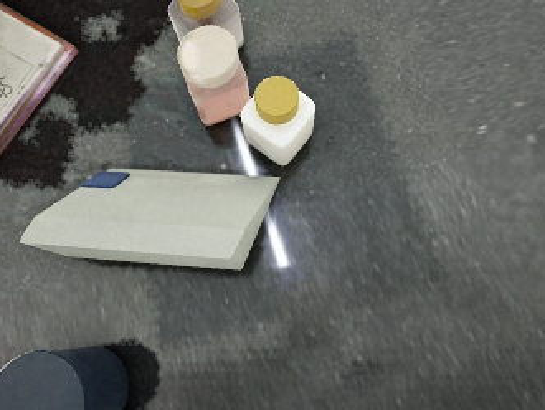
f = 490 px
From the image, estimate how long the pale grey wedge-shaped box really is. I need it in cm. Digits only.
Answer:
13.0
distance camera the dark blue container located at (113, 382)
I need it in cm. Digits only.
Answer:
29.3
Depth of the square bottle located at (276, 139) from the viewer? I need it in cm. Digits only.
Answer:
30.6
